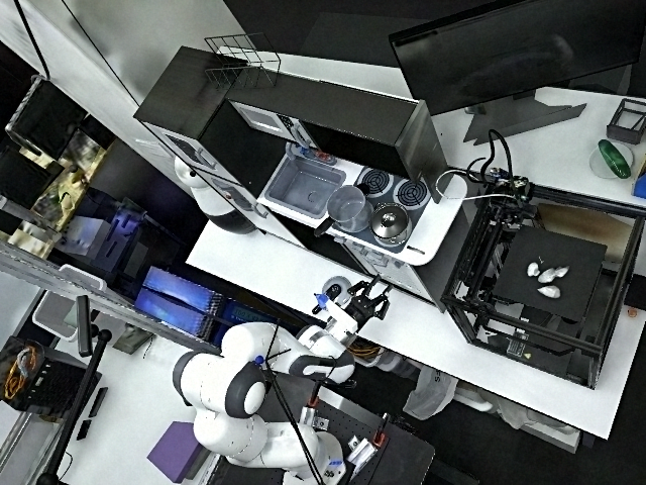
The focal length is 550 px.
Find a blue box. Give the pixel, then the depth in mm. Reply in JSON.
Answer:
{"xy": [229, 305], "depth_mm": 2306}

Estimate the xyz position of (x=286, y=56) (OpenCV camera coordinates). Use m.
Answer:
(-0.148, -0.746, 2.208)

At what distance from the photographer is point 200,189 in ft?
7.391

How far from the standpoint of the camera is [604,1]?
131.9 cm

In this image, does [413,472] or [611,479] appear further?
[611,479]

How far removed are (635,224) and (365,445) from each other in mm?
980

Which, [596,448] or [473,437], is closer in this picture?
[596,448]

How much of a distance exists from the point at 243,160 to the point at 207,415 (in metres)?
0.870

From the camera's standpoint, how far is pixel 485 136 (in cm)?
169.9

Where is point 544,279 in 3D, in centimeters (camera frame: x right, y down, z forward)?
(59.8, 9.9, 148.8)

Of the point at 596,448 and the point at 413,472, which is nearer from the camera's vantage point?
the point at 413,472

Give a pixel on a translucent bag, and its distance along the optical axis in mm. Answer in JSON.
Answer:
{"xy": [430, 393], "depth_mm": 1992}

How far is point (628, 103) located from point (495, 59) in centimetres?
42.4

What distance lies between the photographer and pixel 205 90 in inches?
65.32

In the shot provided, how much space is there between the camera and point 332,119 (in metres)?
1.419

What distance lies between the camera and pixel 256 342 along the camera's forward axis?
121.7 cm

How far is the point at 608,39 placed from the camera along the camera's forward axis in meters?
1.442

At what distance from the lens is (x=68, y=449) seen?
2579mm

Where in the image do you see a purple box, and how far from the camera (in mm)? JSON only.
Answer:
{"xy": [186, 448], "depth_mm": 2249}

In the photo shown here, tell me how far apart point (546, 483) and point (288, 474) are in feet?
4.624
